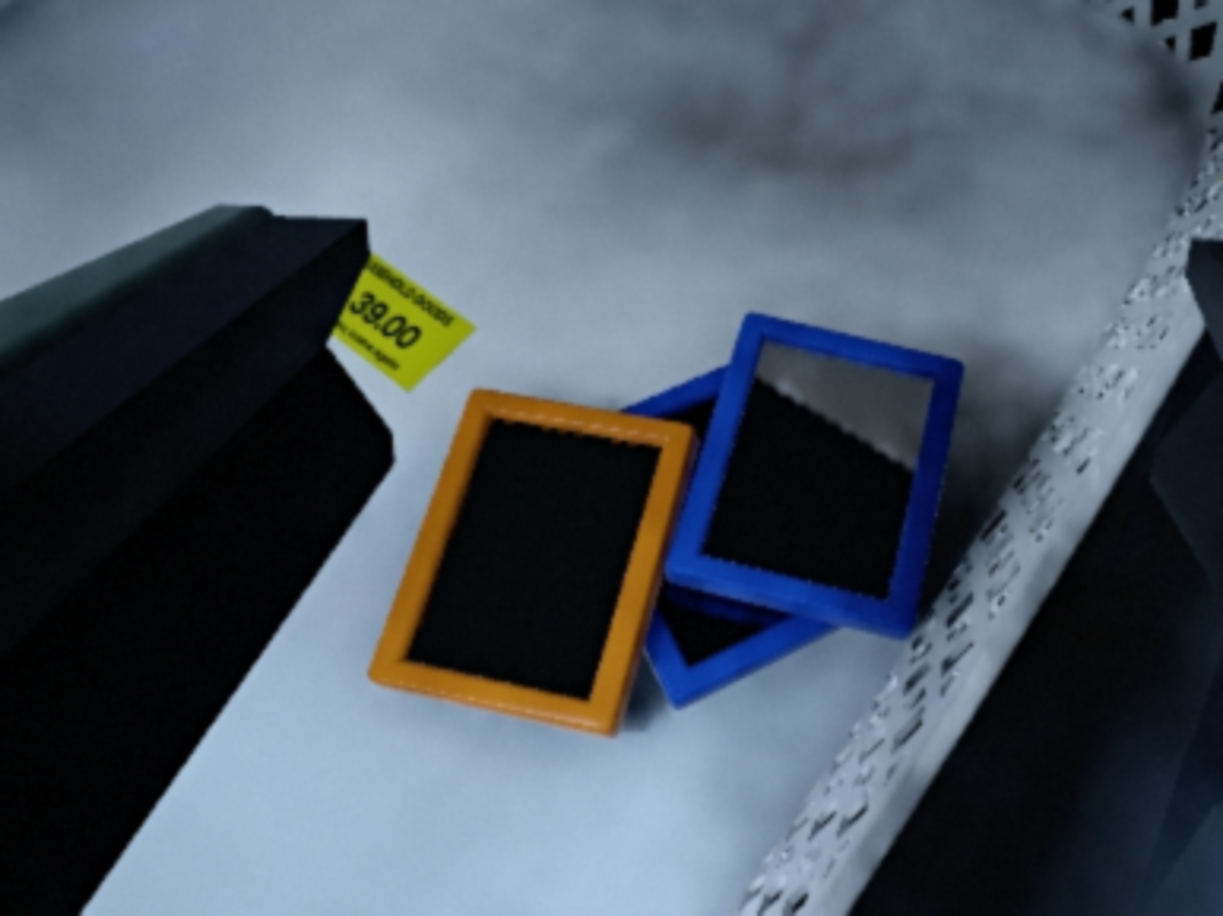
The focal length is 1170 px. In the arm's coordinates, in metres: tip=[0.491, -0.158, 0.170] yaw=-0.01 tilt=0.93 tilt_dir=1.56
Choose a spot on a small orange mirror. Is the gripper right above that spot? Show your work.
Small orange mirror: pixel (568, 486)
Spot straight below the gripper: (765, 676)
Gap right in the picture ≈ -0.033 m
Gap up in the picture ≈ 0.028 m
Picture right, in the arm's axes = (cos(yaw), sin(yaw)) = (cos(-0.01), sin(-0.01)) = (1.000, -0.010)
Picture up, in the arm's axes = (-sin(yaw), cos(yaw)) = (0.010, 1.000)
Move = gap right × picture right + gap up × picture up = -0.033 × (1.000, -0.010) + 0.028 × (0.010, 1.000) = (-0.033, 0.028) m
Target = tip + move = (0.491, -0.158) + (-0.033, 0.028) = (0.458, -0.130) m
Length of the move = √((-0.033)² + 0.028²) = 0.043 m
Lined up (within 0.02 m)? 0.043 ≥ 0.02, so no
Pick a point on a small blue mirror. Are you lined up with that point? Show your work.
Small blue mirror: pixel (850, 521)
Spot straight below the gripper: (765, 676)
Gap right in the picture ≈ 0.014 m
Gap up in the picture ≈ 0.023 m
Picture right, in the arm's axes = (cos(yaw), sin(yaw)) = (cos(-0.01), sin(-0.01)) = (1.000, -0.010)
Picture up, in the arm's axes = (-sin(yaw), cos(yaw)) = (0.010, 1.000)
Move = gap right × picture right + gap up × picture up = 0.014 × (1.000, -0.010) + 0.023 × (0.010, 1.000) = (0.014, 0.023) m
Target = tip + move = (0.491, -0.158) + (0.014, 0.023) = (0.505, -0.135) m
Length of the move = √(0.014² + 0.023²) = 0.027 m
Lined up (within 0.02 m)? 0.027 ≥ 0.02, so no
